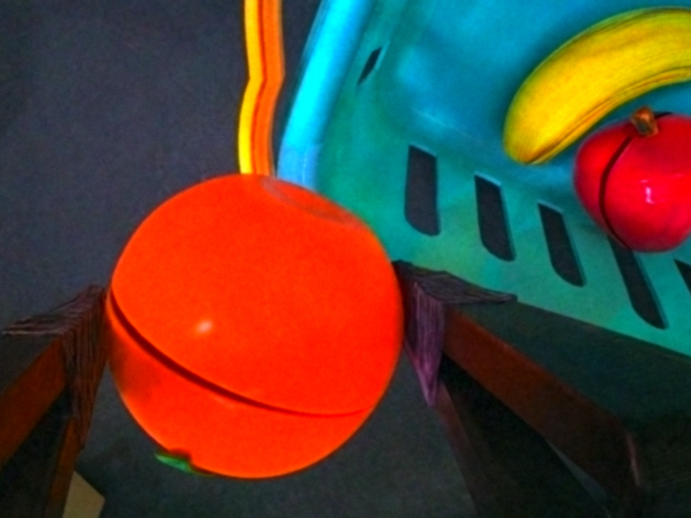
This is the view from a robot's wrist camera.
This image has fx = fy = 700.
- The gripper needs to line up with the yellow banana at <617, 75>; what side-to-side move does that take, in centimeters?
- 14 centimeters right.
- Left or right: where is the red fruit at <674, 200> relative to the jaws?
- Right.
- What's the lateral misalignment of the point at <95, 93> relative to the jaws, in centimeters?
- 6 centimeters left.
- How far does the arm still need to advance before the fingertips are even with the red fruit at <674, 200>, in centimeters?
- 9 centimeters.
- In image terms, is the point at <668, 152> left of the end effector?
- No.
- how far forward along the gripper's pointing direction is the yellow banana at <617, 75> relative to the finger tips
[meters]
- 0.12 meters.
